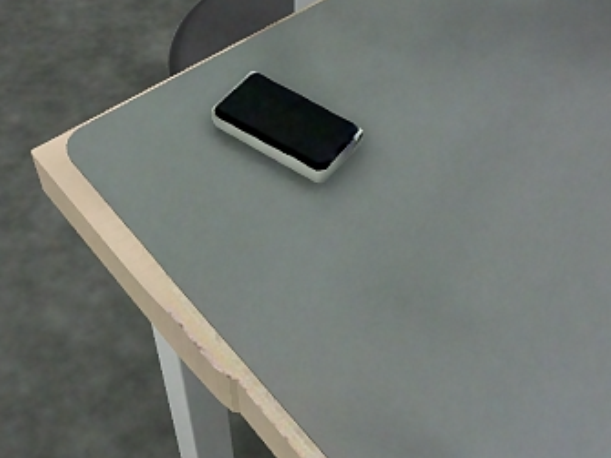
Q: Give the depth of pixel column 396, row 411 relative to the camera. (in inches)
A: 28.3 in
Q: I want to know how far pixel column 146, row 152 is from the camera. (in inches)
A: 33.9 in
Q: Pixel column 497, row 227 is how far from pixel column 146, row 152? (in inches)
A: 11.2 in
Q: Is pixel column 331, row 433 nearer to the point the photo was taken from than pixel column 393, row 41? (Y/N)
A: Y
